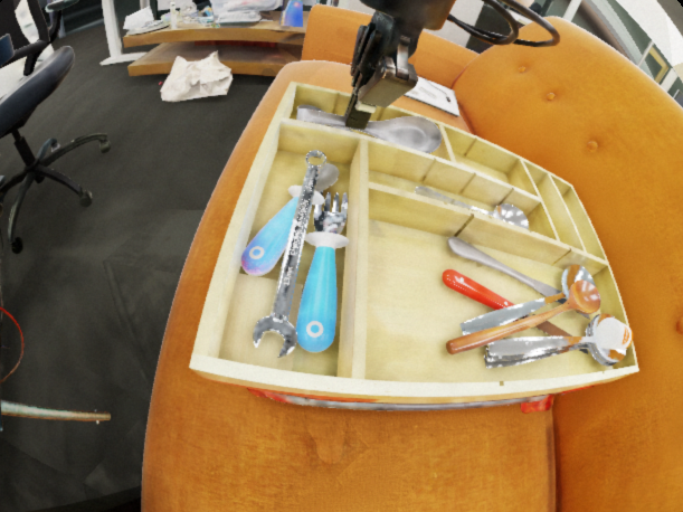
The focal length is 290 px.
depth reading for the metal spoon at x=501, y=347	0.199 m
viewer distance to the silver wrench at x=286, y=287	0.183 m
the metal spoon at x=501, y=347 / the white rectangular sheet at x=435, y=100 distance	0.744 m
the blue handled utensil at x=315, y=303 range from camera	0.181 m
distance from the silver wrench at x=286, y=287 to the spot at x=284, y=172	0.120 m
